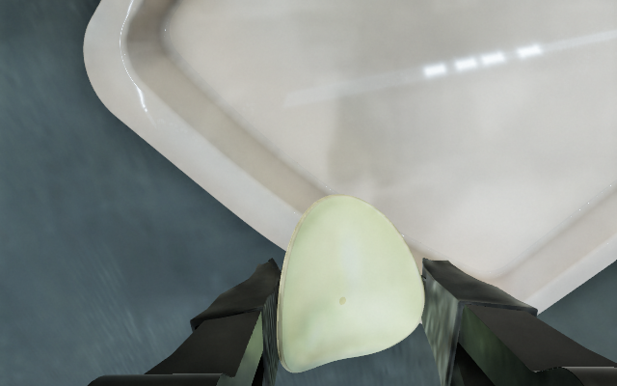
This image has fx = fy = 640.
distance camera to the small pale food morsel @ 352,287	149 mm
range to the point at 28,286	210 mm
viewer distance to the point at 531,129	172 mm
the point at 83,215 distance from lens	194 mm
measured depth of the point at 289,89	168 mm
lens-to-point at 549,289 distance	187 mm
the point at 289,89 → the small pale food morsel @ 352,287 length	55 mm
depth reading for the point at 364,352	166 mm
